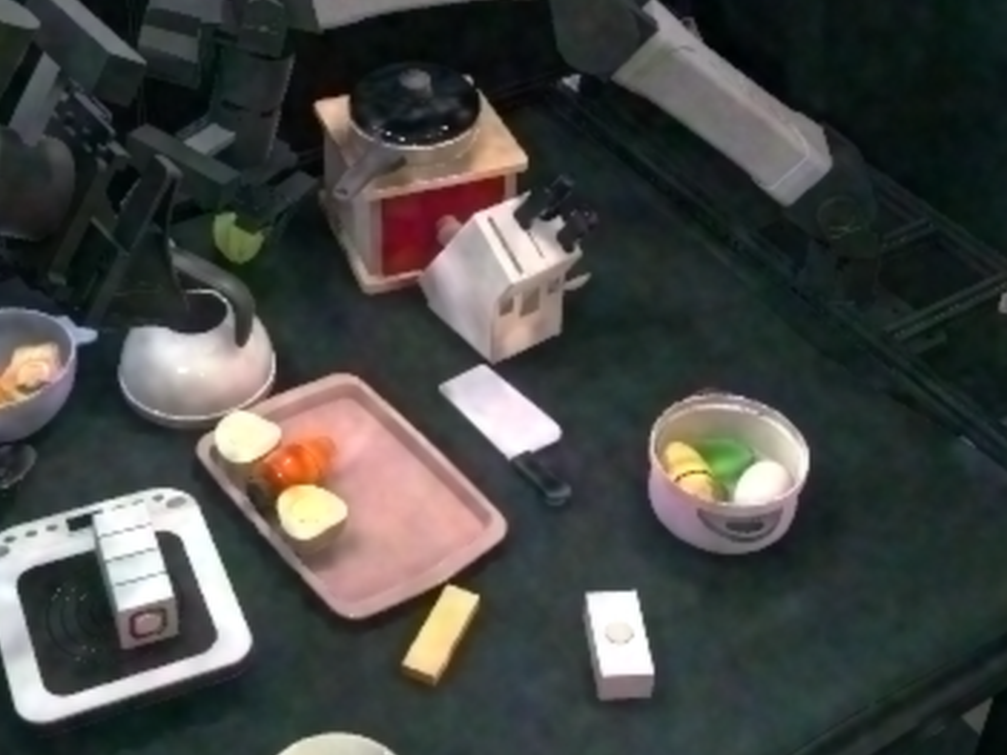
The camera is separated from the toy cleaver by 131 cm.
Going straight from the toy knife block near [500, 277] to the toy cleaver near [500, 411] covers 11 cm.
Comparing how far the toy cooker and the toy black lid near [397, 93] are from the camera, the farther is the toy black lid.
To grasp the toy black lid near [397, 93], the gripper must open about 11 cm.
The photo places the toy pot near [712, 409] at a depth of 126 cm.
